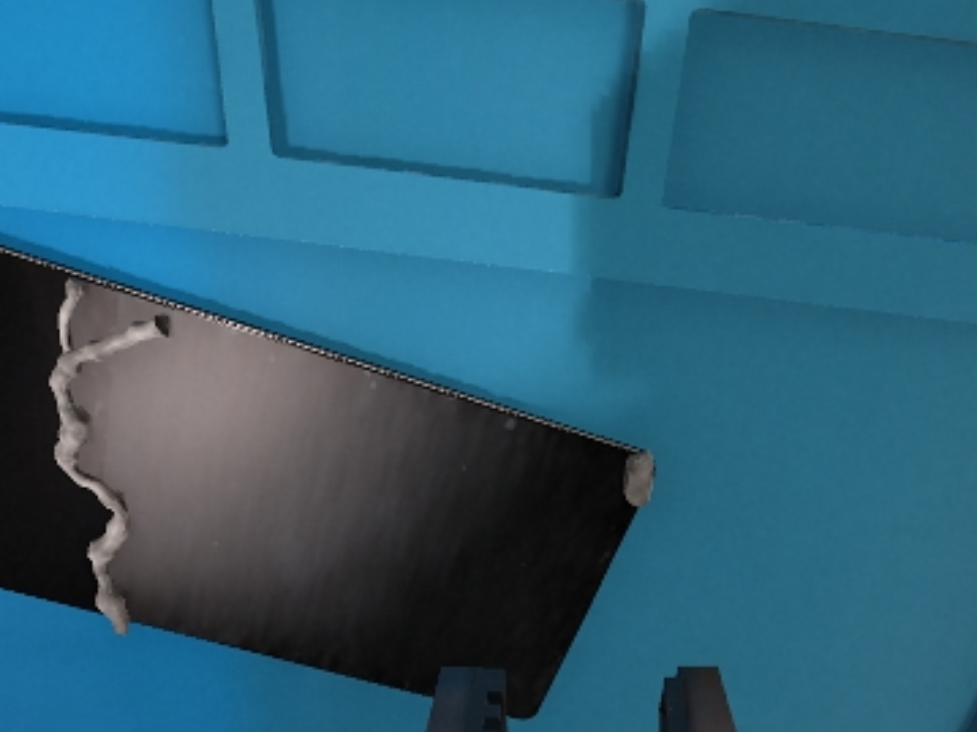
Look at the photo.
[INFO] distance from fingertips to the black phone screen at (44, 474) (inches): 4.4
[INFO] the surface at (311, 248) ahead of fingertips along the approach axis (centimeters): 4.3
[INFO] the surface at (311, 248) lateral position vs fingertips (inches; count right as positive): -1.8
